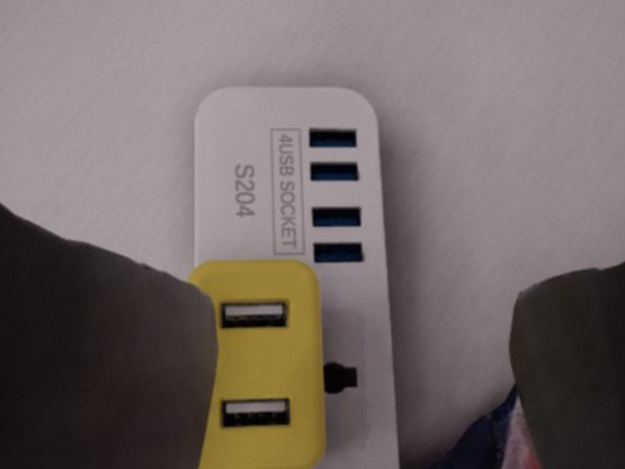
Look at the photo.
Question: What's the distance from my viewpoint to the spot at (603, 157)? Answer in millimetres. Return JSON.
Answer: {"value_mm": 247}

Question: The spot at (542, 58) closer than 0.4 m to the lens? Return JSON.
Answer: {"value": true}

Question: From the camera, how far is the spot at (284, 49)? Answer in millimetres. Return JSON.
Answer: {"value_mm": 245}

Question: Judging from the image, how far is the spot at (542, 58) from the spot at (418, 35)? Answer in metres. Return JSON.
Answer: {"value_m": 0.042}

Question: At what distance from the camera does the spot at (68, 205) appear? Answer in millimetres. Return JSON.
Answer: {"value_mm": 225}

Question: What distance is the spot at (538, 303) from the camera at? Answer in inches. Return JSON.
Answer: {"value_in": 3.5}

